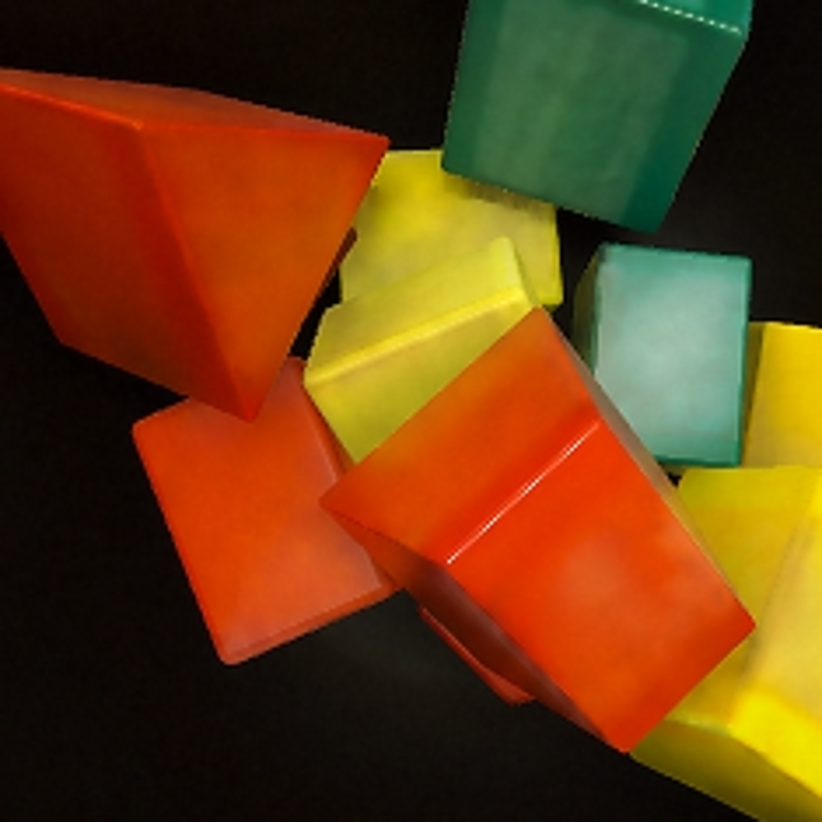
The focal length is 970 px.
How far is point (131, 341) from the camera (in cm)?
13.7
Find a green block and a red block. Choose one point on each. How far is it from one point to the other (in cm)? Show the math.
Green block: at (599, 33), depth ≈ 13.2 cm
Red block: at (589, 596), depth ≈ 11.1 cm
Gap in the image plane ≈ 7.2 cm
Depth gap = 13.2 - 11.1 = 2.1 cm
Total distance = sqrt(gap in the image plane^2 + depth gap^2) = sqrt(7.2^2 + 2.1^2) = 7.5 cm
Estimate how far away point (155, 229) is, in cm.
11.4
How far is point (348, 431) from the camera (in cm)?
14.0
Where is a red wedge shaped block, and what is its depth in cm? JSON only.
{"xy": [162, 187], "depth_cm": 10.8}
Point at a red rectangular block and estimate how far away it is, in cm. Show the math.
Location: (232, 505)
Edges: (220, 409), (315, 629)
Size in pixels = sqrt((315 - 220)^2 + (629 - 409)^2) = 240 px
Physical size ≈ 3.4 cm
Distance from the camera = focal length * physical size / size in pixels = 970 * 3.4 / 240 = 13.7 cm
